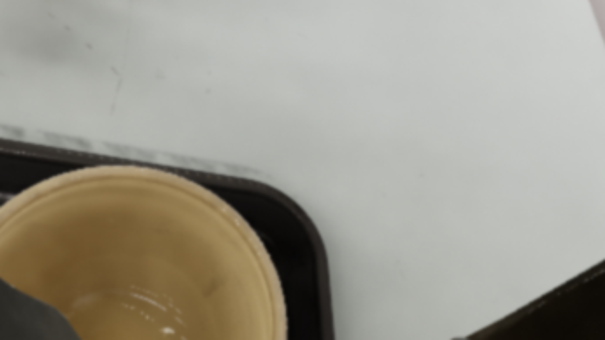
> What is the projected distance from the fingertips to point (398, 182) along the approach direction?
Roughly 9.0 inches ahead of the tips.
> Is the gripper more to the left than point (398, 182) is?
yes
